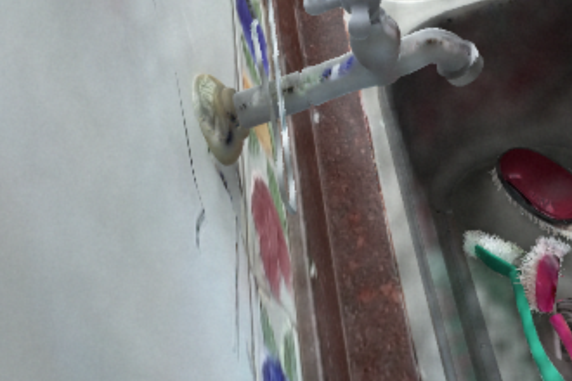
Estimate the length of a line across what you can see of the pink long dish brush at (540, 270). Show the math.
Physical span ≈ 7.4 cm
Edge pixels: (530, 308), (549, 239)
Apparent span = √((549 - 530)² + (308 - 239)²) = 72 px
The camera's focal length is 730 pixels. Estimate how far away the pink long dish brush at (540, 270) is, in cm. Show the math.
Depth = focal length · physical span / apparent span = 730 · 7.4 / 72 = 75.0 cm
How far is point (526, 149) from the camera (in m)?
0.85
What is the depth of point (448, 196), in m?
0.88
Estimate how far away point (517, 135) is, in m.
0.90
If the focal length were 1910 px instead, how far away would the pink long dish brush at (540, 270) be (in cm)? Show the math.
Depth = focal length · physical span / apparent span = 1910 · 7.4 / 72 = 196.3 cm
